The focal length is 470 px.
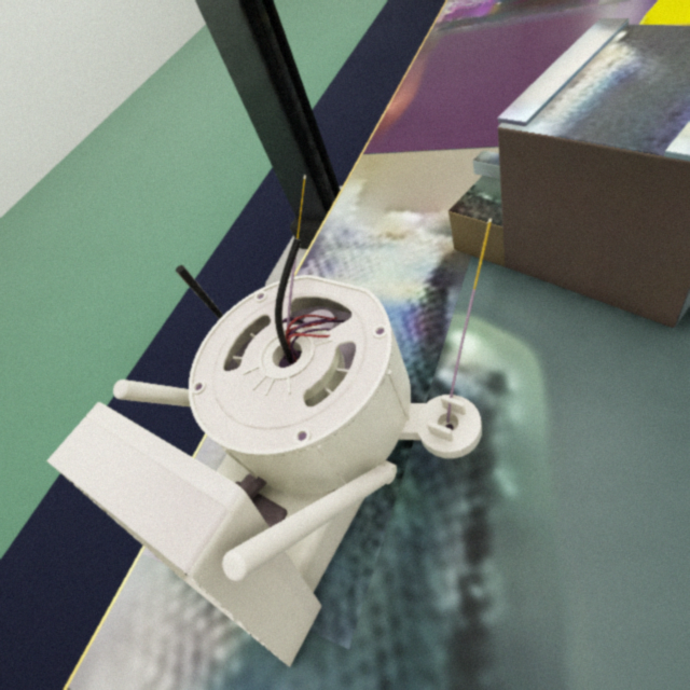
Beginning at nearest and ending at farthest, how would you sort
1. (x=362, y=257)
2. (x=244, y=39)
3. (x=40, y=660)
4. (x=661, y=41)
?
(x=661, y=41) < (x=362, y=257) < (x=244, y=39) < (x=40, y=660)

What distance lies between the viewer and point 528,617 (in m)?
0.24

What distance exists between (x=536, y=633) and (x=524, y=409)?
0.13 m

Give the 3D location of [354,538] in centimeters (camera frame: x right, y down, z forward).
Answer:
(0.6, 11.9, 28.7)

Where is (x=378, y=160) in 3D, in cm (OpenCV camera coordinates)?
(3.8, -20.9, 52.8)

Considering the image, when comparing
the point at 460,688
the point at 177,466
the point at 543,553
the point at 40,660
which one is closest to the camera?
the point at 177,466

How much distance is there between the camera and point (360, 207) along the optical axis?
0.48 m

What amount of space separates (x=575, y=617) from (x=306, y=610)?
0.14m

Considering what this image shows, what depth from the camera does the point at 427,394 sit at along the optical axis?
1.089 ft

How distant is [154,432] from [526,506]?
1289mm

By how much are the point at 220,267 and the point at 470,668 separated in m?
1.67

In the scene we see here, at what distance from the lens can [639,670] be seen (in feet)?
0.70

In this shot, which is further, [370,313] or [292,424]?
[370,313]

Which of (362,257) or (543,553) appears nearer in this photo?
(543,553)

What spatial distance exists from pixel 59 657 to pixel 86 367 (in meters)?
0.90

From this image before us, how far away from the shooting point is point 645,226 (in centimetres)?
26.8

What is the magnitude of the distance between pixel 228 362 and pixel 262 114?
3.079 ft

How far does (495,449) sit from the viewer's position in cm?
29.5

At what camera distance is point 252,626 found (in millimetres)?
209

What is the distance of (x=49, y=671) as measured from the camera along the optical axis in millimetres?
1041

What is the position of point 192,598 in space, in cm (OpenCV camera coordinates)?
(-9.6, 16.0, 29.5)

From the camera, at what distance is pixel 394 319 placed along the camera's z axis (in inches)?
15.03

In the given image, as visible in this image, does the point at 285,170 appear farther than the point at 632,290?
Yes
